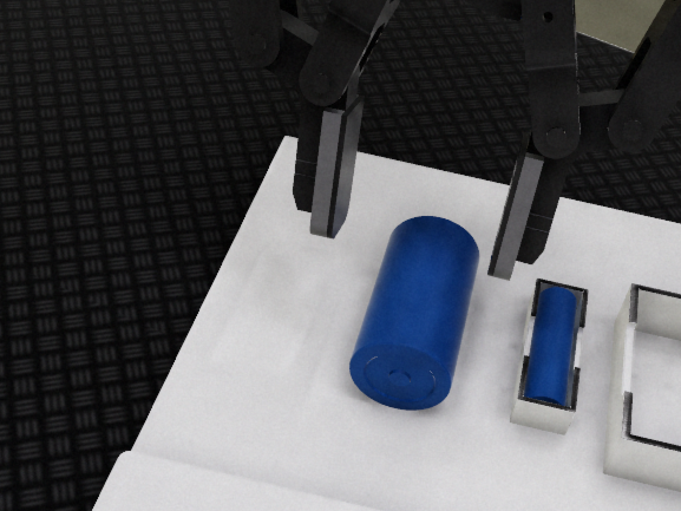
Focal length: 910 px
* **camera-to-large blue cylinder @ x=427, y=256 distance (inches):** 11.5
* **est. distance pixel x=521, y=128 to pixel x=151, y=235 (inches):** 6.7
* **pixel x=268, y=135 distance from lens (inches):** 15.5
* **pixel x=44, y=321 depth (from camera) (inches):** 12.5
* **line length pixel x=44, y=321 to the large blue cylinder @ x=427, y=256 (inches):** 5.2
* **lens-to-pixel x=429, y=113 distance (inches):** 16.2
